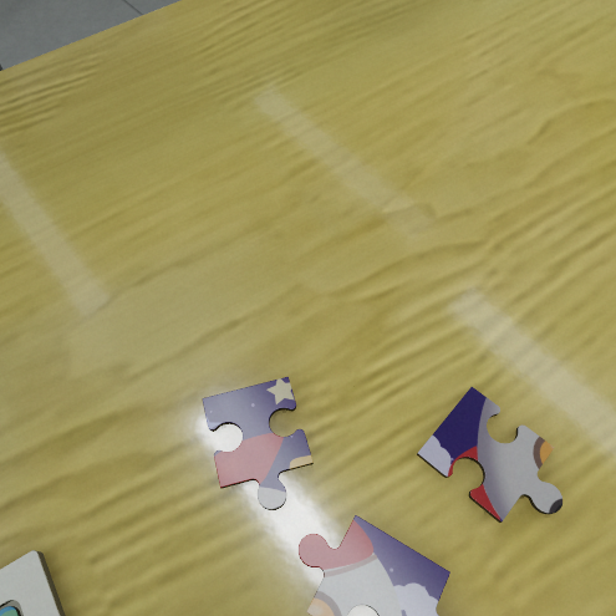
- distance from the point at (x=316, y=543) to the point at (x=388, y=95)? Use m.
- Roughly 0.198 m.
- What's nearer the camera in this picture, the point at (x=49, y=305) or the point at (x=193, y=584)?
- The point at (x=193, y=584).
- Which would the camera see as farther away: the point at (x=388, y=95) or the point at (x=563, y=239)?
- The point at (x=388, y=95).
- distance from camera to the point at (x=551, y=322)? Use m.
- Roughly 0.202 m.
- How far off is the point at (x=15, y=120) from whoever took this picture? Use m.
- Roughly 0.249 m.
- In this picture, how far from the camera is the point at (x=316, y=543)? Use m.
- Roughly 0.161 m.
